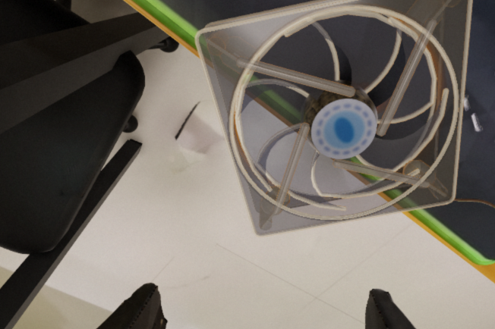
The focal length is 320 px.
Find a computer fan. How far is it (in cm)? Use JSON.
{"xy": [286, 127], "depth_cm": 17.3}
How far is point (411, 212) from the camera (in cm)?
22.6
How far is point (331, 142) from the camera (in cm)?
17.0
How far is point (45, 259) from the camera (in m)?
0.621
